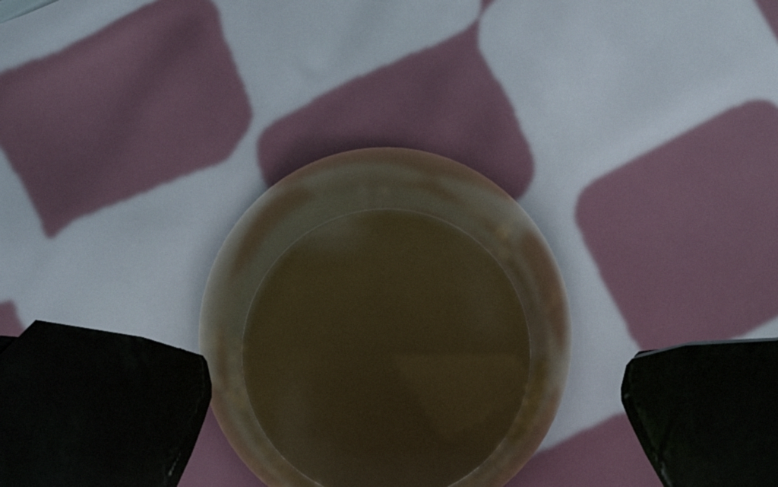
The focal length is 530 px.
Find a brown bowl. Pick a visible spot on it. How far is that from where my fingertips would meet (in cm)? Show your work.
Where the fingertips would meet: at (412, 346), depth ≈ 10.7 cm
Brown bowl: at (427, 290), depth ≈ 12.1 cm
Ahead = object depth - fingertip depth = 12.1 - 10.7 = 1.4 cm
Right of the fingertips ≈ 0.4 cm
Down from the fingertips ≈ -1.0 cm
Total distance = √(ahead² + right² + down²) = √(1.4² + 0.4² + (-1.0)²) = 1.8 cm
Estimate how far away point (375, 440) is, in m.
0.119
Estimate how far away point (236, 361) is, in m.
0.124
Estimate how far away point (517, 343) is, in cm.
12.1
